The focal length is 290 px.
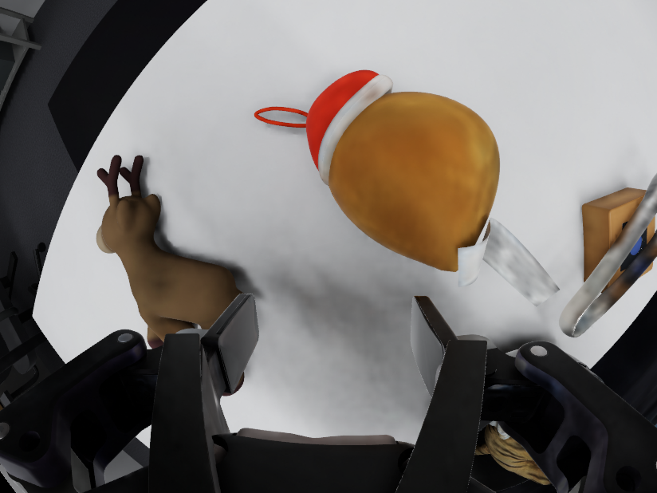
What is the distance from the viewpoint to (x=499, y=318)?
242mm

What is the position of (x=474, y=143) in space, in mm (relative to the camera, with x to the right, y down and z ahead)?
(76, -54, 133)

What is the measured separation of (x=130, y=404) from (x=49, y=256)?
37.9 cm

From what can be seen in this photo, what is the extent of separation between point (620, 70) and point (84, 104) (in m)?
1.744

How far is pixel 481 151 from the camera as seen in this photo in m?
0.135

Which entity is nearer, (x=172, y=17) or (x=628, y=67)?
(x=628, y=67)

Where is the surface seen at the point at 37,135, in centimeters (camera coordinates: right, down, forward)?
(-167.4, -58.2, 98.9)

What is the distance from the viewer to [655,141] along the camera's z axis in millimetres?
172

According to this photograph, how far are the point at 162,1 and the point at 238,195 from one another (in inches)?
51.56

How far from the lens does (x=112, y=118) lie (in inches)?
8.68

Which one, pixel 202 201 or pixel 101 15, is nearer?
pixel 202 201

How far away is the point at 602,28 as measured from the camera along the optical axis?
149 mm

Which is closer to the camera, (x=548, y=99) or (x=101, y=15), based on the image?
(x=548, y=99)

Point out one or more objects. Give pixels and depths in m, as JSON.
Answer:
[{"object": "orange-brown block", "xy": [605, 214], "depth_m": 0.172}]

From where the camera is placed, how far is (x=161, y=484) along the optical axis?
0.091 feet

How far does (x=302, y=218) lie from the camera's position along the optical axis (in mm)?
232

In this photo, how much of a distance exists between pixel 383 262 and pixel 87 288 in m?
0.349

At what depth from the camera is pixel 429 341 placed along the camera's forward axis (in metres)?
0.087
